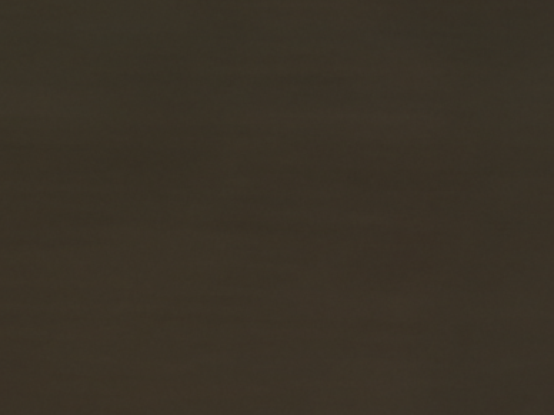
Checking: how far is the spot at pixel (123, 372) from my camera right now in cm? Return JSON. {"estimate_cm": 43.4}
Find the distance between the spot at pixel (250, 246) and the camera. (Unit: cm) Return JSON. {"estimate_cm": 44.5}
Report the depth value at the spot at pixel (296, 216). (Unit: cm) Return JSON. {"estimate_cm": 44.8}
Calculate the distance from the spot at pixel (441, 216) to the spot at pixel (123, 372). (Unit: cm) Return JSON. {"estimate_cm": 4.5}
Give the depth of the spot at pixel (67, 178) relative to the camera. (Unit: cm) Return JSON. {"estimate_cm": 45.6}
